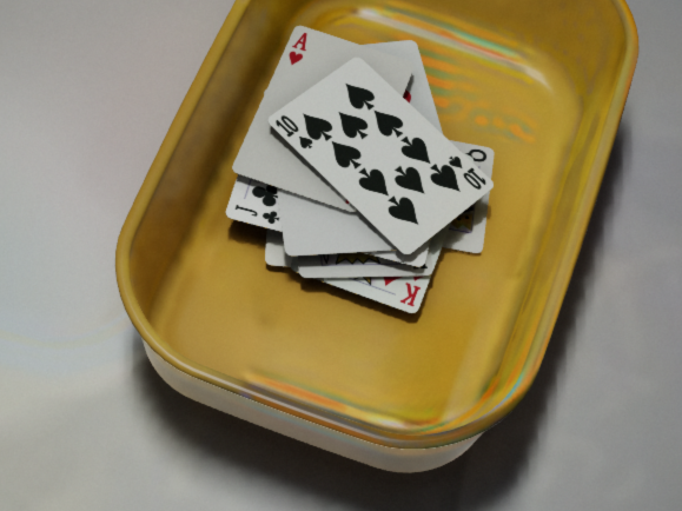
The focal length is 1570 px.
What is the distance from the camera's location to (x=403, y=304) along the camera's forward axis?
653mm

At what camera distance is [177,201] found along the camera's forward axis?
0.64 metres

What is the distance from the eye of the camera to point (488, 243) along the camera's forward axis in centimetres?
68.2

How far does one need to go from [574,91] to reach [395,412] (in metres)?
0.18

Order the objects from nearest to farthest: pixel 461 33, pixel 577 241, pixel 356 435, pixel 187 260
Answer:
pixel 356 435 < pixel 577 241 < pixel 187 260 < pixel 461 33

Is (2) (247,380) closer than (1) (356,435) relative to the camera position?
No

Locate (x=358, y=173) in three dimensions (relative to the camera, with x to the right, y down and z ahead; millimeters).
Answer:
(7, -35, 665)

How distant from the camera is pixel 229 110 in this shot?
67.5cm

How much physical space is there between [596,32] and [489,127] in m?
0.06

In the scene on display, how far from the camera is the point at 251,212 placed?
65.9 centimetres

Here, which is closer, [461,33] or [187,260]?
[187,260]

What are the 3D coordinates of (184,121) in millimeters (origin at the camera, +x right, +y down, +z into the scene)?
(-62, -53, 625)

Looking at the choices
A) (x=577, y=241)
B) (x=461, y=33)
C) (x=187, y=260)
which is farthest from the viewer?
(x=461, y=33)

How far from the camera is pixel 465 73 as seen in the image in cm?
72.9

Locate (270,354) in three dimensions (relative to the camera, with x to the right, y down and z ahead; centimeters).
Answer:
(-2.9, 4.1, 64.3)

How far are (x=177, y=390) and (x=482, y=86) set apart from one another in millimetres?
213

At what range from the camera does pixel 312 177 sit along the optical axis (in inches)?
26.19

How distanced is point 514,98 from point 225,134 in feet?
0.46

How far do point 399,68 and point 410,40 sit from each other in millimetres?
25

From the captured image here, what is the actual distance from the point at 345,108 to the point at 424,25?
81 mm

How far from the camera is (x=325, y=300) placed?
65.8 cm

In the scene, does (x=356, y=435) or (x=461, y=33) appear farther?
(x=461, y=33)

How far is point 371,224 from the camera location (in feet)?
2.16
